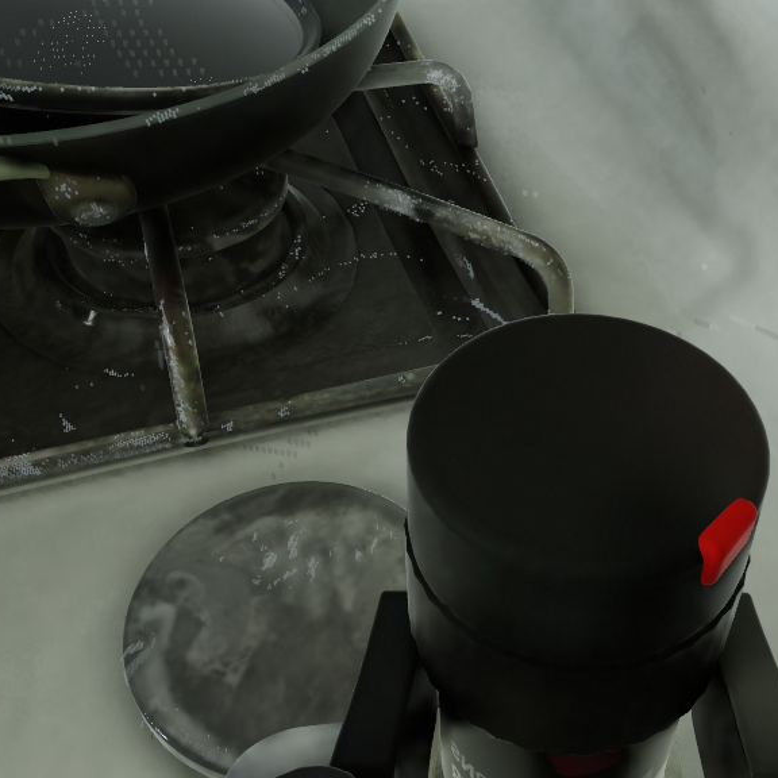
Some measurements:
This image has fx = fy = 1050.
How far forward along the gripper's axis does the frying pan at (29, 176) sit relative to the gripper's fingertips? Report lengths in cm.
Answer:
roughly 10.0 centimeters
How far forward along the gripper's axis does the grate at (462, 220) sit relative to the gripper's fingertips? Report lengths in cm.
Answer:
roughly 15.9 centimeters
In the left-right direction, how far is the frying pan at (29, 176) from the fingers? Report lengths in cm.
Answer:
left: 11.3 centimeters
